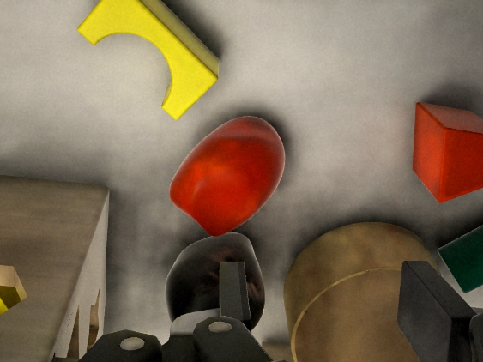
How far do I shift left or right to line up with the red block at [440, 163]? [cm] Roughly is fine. right by 8 cm
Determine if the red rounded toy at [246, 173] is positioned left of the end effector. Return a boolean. true
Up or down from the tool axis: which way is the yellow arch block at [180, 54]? up
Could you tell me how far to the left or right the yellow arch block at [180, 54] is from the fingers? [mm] left by 48 mm
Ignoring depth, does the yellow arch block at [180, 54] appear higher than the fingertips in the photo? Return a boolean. true
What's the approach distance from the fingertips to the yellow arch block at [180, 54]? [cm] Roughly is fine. 10 cm
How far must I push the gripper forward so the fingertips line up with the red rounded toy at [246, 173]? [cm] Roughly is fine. 10 cm
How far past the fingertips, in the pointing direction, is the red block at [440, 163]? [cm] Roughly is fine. 11 cm
